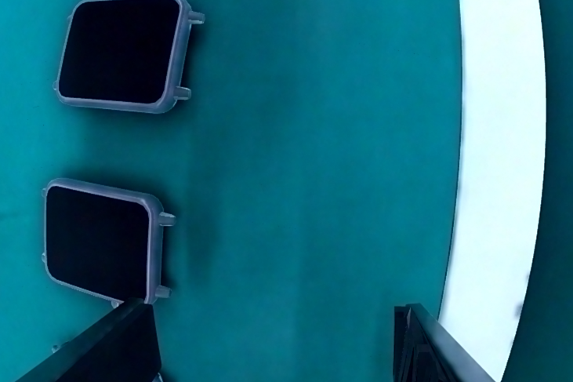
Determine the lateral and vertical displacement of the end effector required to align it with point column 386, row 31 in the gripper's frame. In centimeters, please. Shift 3.6 cm to the right and 8.7 cm up.
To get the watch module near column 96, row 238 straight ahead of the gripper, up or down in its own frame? It's up in the gripper's frame.
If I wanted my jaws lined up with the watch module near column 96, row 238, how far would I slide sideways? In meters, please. From here, 0.061 m to the left.
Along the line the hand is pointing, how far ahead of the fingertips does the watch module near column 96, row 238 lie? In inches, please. Something like 1.0 in.
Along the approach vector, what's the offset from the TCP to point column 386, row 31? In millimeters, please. Estimated 34 mm.
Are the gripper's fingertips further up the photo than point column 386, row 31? No.
